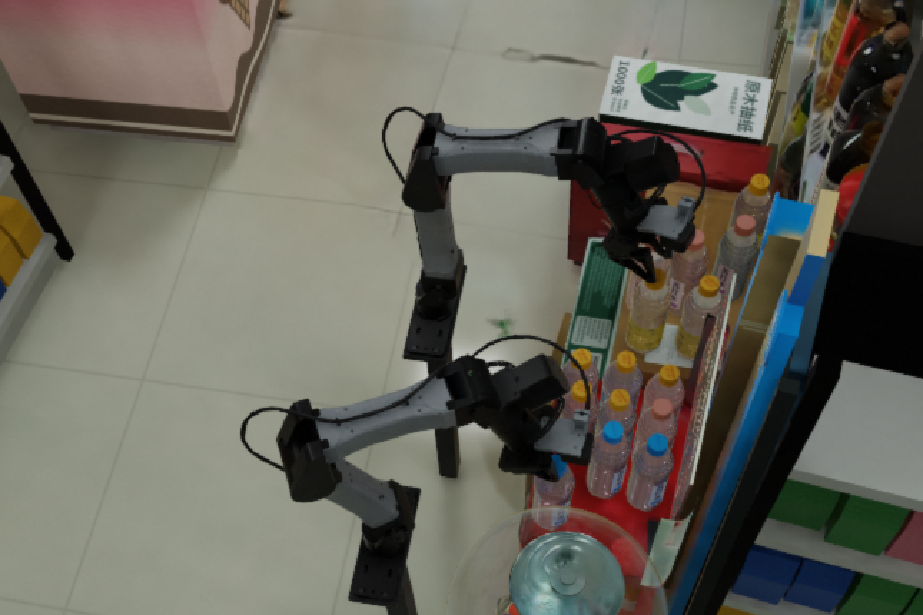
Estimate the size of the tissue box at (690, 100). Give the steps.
True size: about 30.0 cm
Endpoints: (605, 88), (766, 112)
Size in the image = sqrt((766 - 605)^2 + (112 - 88)^2) = 163 px
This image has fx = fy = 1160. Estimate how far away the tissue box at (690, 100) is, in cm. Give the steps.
Depth = focal length * true size / size in the image = 1160 * 30.0 / 163 = 213.5 cm
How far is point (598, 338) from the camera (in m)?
2.10
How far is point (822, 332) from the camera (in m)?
1.62
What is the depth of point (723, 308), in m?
1.64
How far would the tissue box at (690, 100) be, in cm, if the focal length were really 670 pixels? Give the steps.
Depth = focal length * true size / size in the image = 670 * 30.0 / 163 = 123.3 cm
